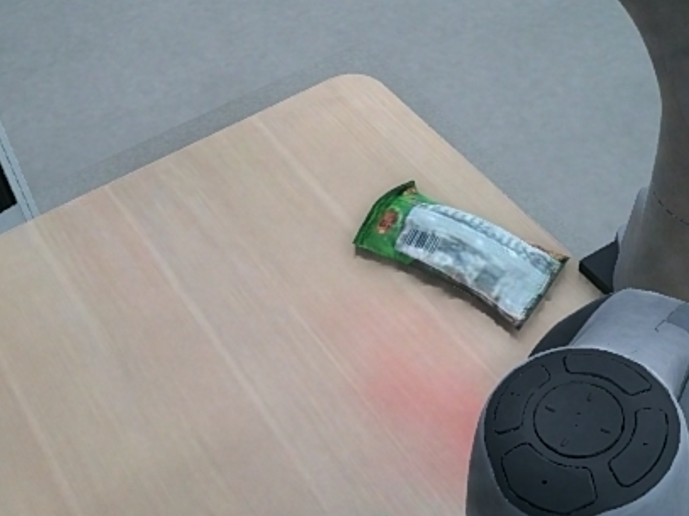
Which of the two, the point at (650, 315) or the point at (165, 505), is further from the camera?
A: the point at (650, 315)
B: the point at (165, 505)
B
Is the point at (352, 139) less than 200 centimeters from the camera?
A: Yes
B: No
A
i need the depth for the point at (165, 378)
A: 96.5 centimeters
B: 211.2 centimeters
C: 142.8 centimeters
A
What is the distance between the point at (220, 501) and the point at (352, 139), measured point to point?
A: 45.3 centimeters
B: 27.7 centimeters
A
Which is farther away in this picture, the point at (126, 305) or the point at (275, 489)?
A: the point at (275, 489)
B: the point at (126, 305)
B
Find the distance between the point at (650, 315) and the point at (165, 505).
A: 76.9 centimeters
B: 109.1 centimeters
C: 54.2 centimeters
C
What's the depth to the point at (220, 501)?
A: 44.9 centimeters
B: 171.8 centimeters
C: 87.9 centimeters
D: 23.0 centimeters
C
